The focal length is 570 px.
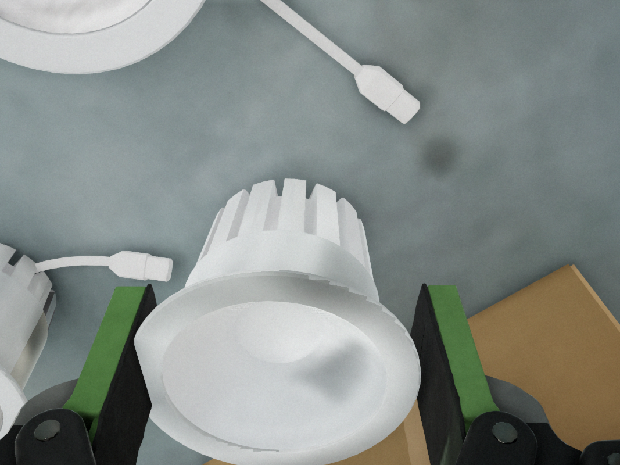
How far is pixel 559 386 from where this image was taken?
0.176m

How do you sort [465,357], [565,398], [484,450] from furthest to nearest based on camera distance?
[565,398] > [465,357] > [484,450]

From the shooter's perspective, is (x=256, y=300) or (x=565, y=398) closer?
(x=256, y=300)

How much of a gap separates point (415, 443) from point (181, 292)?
0.385ft

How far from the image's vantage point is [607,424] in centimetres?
15.8

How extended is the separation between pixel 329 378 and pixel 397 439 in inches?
2.83

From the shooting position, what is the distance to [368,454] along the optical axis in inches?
8.07

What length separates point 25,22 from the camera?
0.109 m

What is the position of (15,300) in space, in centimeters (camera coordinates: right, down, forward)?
(-9.5, 2.2, 18.2)

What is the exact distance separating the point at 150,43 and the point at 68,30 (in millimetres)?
16

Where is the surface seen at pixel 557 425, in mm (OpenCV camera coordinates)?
(73, 57, 167)

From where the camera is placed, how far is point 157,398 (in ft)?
0.440

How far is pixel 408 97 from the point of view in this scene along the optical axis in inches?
6.56

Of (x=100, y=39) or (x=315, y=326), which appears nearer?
(x=100, y=39)

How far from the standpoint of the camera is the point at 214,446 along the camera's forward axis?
0.144 meters

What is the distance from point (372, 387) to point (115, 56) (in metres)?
0.092

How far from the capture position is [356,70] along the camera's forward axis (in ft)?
0.537

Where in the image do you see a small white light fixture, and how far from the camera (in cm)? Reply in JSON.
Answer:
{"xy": [227, 378], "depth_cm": 14.6}
